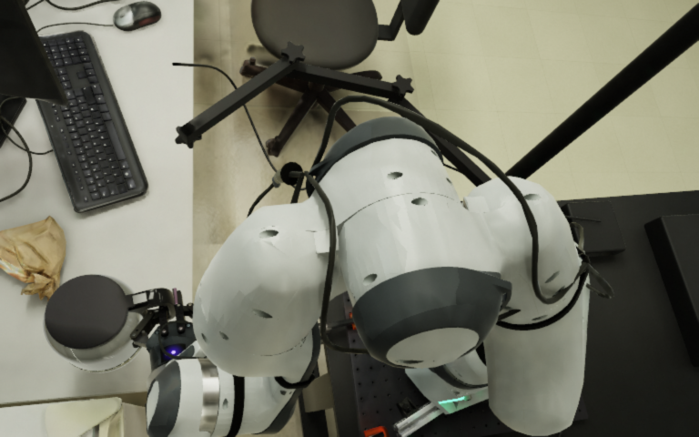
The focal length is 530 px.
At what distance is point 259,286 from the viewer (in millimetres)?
402

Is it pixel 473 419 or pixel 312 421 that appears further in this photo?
pixel 312 421

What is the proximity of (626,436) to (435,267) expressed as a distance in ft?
3.05

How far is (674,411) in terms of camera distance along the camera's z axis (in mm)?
1096

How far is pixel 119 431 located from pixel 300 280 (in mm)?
714

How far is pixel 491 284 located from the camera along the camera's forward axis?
1.256 ft

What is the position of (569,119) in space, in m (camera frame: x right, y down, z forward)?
(0.330, -0.148, 0.796)

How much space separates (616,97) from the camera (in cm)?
71.5

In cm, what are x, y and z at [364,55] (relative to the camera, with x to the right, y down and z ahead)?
(5.0, -54.6, 177.6)

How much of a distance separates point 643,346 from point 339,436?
0.69 meters

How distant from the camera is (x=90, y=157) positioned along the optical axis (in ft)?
3.85

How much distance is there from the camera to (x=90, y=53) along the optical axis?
1.27m

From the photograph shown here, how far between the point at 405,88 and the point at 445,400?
1.869 ft

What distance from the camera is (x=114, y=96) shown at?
4.101ft

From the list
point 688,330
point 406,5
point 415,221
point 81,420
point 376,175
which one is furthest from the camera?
point 406,5

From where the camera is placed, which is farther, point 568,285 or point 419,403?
point 419,403

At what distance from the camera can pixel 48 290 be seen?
103.8 centimetres
